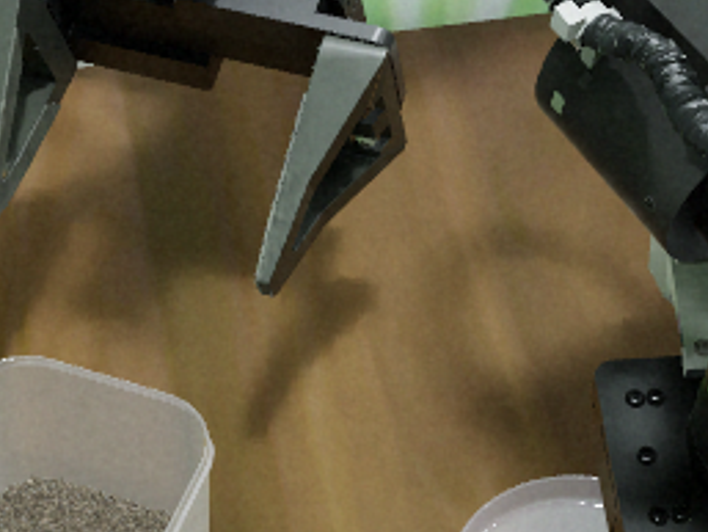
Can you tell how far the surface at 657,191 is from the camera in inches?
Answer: 19.9 inches.
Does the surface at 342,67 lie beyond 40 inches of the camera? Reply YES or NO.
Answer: NO.
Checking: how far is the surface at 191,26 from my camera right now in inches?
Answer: 24.3 inches.
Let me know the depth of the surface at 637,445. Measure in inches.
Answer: 22.2 inches.
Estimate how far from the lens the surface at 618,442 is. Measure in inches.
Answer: 22.2 inches.
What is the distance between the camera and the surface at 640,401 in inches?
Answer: 22.4 inches.
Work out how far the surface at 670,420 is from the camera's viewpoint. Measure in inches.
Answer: 22.4 inches.
